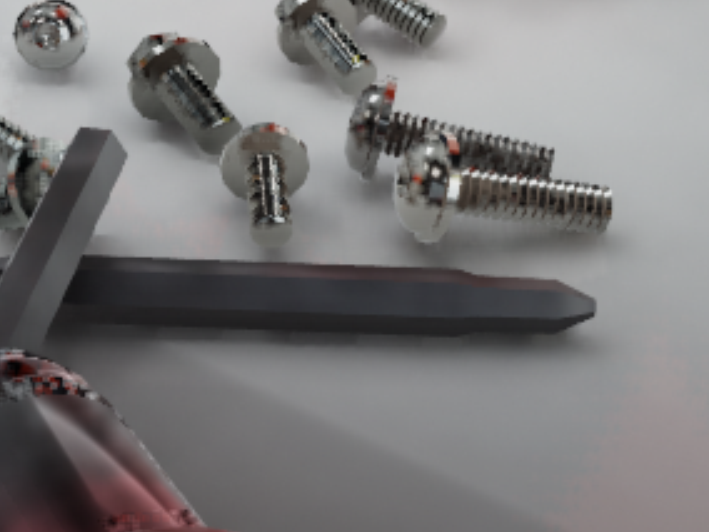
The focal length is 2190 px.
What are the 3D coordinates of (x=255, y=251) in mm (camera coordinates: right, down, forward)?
(-11, -2, 244)

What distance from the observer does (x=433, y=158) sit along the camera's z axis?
24.0 cm

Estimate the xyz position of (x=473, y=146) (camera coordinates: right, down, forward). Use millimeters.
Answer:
(14, -14, 259)

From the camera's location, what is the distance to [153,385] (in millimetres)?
213

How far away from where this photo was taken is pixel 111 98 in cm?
28.8

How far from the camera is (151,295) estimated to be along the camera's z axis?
0.727ft

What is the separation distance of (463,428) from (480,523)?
0.057 feet

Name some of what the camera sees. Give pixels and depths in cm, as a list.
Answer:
- silver screw (453,183): 23.8 cm

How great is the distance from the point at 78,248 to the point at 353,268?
0.092ft

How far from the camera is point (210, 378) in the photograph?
21.5 cm

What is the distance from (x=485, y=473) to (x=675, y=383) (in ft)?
0.091

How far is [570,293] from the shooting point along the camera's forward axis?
8.78 inches

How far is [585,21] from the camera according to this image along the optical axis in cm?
32.6

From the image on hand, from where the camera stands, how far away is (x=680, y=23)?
0.326 meters
